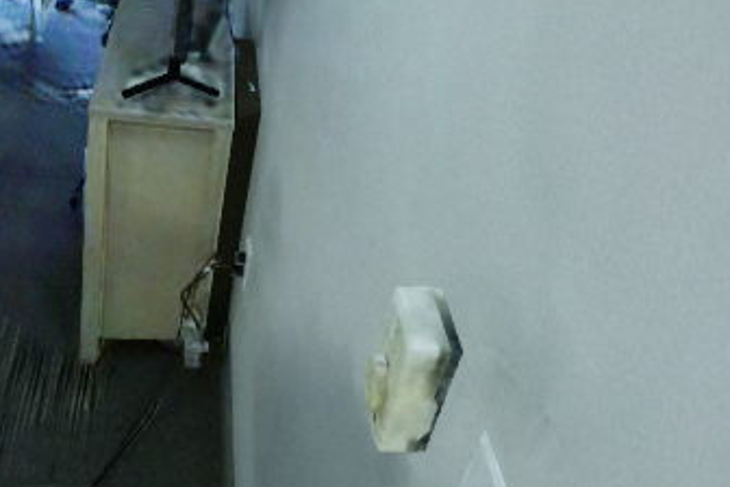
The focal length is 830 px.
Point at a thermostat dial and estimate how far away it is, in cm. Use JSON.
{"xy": [376, 390], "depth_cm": 64.1}
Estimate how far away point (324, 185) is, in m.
1.16
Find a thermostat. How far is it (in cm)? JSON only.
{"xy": [422, 322], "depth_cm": 62.4}
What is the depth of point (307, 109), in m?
1.35
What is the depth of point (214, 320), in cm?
225.2
